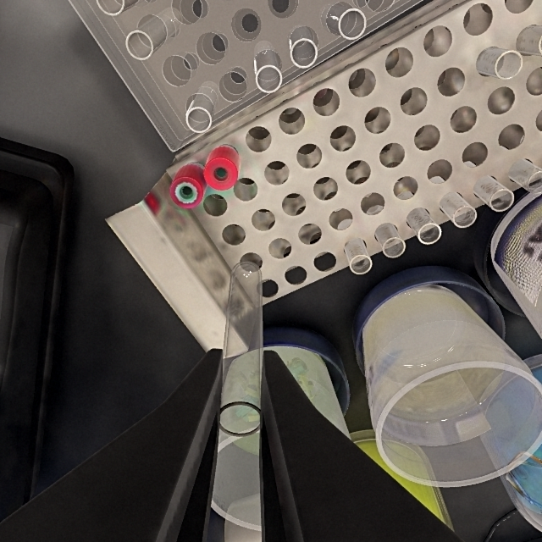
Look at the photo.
Straight-line distance, the test tube at 519,171 to the surface at 96,338? Reply in plain English.
Answer:
Close to 308 mm.
Straight-line distance, the surface at 61,159 to the surface at 190,530? Reply in plain English.
Answer:
Close to 253 mm.
Straight-line distance, the surface at 90,141 to the surface at 269,403? Reply in plain English.
Answer:
Close to 258 mm.
